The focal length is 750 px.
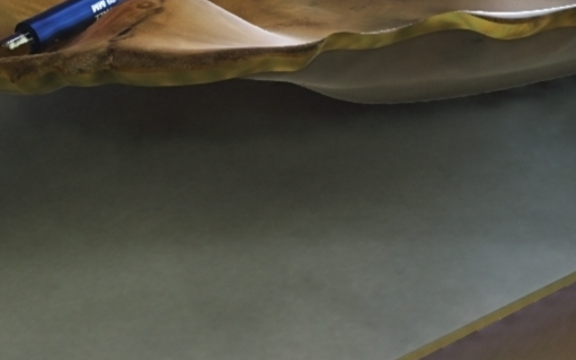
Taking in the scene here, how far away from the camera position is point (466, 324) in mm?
153

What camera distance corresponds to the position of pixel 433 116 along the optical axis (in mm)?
222

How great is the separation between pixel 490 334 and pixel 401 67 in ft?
0.23

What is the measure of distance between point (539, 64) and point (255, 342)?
4.45 inches

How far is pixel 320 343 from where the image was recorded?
15.0 cm

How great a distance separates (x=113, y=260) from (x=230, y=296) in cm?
3.2

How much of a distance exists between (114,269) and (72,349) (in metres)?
0.03

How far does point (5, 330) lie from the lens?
158 mm

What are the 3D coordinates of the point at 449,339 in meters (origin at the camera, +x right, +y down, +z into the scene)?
(0.031, 0.031, 0.151)

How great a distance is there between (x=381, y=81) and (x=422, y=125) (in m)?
0.02

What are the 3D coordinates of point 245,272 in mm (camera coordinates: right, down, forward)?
(-10, 21, 170)

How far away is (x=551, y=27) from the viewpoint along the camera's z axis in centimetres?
17.6

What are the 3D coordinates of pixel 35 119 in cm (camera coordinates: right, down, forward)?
(-8.3, -2.0, 24.0)

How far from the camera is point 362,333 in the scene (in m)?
0.15

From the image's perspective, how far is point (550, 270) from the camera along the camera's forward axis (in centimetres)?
16.5

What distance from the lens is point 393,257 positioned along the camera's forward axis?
171 millimetres

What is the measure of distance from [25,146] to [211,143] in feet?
0.19

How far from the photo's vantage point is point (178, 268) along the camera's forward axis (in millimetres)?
172
